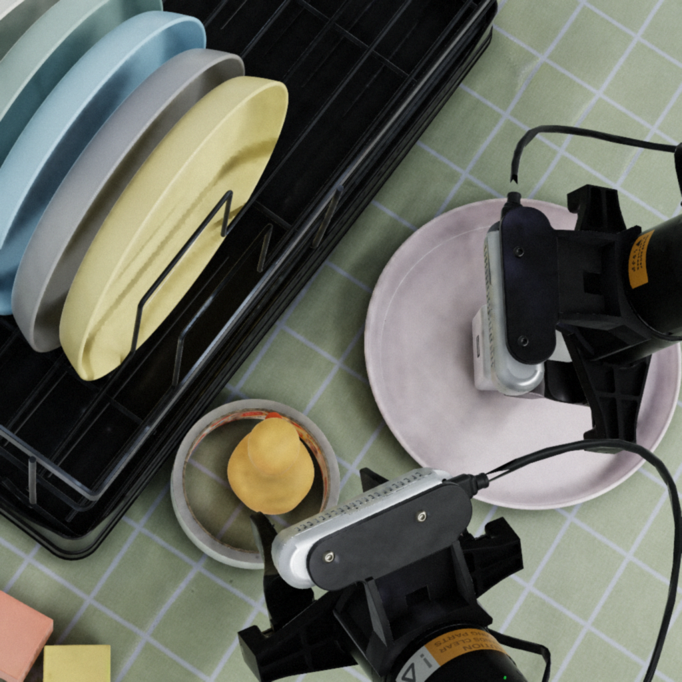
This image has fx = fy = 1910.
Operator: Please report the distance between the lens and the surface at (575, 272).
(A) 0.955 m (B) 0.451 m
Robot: A
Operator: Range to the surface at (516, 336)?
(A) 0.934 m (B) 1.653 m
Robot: A
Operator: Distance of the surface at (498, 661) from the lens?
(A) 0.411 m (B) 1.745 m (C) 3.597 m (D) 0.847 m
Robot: D
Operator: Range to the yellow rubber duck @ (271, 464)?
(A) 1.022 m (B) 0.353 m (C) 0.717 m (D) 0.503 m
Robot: A
